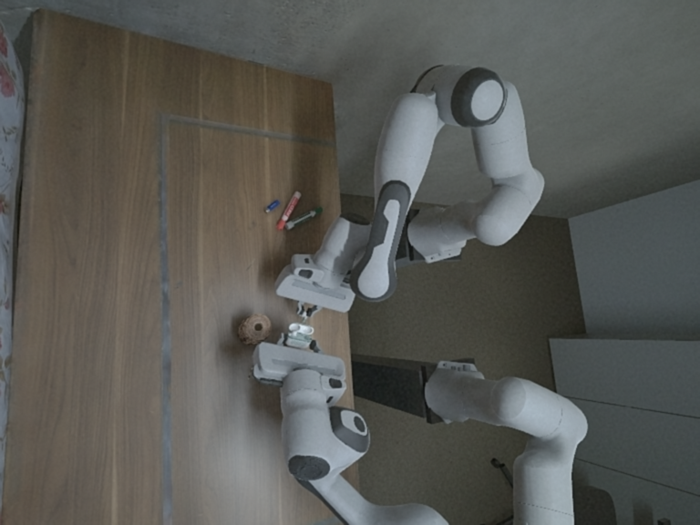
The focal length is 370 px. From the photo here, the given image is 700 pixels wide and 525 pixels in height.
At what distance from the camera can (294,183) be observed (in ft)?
3.466

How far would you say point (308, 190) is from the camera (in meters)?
1.073

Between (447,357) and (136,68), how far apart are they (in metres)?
2.080

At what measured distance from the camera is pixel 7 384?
71.0cm

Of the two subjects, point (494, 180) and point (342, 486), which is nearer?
point (342, 486)

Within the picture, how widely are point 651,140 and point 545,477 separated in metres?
1.758

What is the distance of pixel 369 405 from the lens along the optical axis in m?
1.999

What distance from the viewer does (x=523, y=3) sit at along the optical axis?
922mm

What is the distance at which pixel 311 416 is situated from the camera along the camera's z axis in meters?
0.650

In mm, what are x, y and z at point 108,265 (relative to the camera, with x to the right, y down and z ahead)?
(-536, 7, 817)

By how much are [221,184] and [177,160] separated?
0.115 metres

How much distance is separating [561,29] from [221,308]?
1.183m

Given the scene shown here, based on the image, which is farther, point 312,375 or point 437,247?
point 437,247

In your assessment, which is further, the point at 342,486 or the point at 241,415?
the point at 241,415

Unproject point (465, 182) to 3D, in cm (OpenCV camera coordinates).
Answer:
(66.1, -45.7, 211.4)

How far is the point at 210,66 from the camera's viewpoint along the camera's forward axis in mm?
1000

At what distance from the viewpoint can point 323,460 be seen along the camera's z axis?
608 mm

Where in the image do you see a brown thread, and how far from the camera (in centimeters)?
(249, 336), 85.2 centimeters
